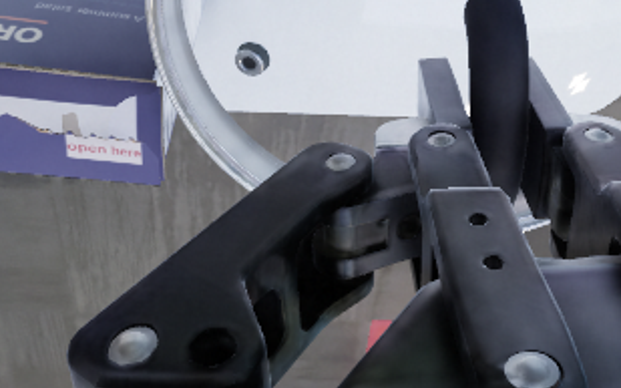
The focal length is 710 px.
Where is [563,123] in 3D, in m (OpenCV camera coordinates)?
(0.049, -0.014, 0.133)

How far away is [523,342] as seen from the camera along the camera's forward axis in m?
0.078

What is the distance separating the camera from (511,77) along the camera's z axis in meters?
0.136

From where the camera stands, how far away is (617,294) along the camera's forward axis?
0.093m

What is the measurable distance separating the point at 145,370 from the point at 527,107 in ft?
0.298

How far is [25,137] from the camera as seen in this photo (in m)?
0.238

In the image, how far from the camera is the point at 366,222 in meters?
0.122

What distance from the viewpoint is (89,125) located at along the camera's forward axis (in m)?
0.235

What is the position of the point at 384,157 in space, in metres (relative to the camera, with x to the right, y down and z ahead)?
(0.014, -0.007, 0.132)

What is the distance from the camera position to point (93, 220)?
4.381ft

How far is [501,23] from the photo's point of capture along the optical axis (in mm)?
135

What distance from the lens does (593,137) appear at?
0.401 ft

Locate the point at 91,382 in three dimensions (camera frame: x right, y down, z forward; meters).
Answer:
(-0.024, 0.021, 0.086)
